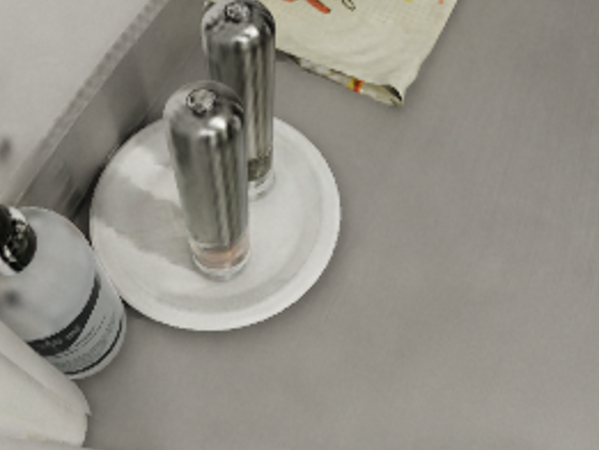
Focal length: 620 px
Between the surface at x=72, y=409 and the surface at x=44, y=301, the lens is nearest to the surface at x=44, y=301.
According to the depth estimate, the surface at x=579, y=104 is 67 centimetres from the camera.
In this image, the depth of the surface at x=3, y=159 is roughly 45 centimetres.
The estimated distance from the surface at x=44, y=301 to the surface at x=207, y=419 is 18 centimetres.
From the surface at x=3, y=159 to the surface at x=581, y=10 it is 72 centimetres.
